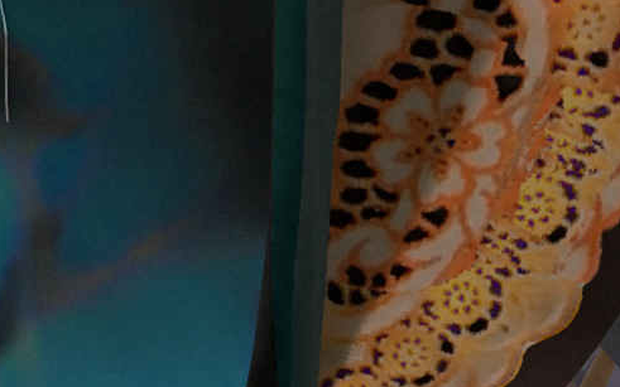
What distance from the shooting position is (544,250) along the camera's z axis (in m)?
0.249

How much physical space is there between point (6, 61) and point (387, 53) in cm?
10.3

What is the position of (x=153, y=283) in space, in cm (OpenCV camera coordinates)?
(-4.5, 2.6, 23.4)

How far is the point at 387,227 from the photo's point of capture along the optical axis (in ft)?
0.800

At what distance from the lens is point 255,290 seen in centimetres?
23.6

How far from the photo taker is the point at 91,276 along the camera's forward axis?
23.4cm

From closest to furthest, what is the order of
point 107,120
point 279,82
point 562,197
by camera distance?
point 279,82
point 107,120
point 562,197

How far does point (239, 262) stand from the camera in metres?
0.233

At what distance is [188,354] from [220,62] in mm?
87

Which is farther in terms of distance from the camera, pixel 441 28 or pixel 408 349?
pixel 408 349

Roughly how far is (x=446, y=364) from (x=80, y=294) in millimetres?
112

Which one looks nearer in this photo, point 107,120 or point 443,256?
point 107,120

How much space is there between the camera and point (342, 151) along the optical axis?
0.237m

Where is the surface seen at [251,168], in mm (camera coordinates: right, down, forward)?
(-16, -7, 225)

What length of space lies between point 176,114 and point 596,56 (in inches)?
4.63

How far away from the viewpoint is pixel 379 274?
248 millimetres

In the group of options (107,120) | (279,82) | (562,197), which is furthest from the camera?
(562,197)

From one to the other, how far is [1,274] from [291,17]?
0.560 feet

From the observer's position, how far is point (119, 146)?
22.2 cm

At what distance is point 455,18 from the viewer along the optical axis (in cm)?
22.9

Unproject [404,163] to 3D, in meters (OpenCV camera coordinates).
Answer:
(0.027, -0.009, 0.239)

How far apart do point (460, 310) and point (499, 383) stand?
0.028 metres

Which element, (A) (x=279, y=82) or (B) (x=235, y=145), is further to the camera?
(B) (x=235, y=145)
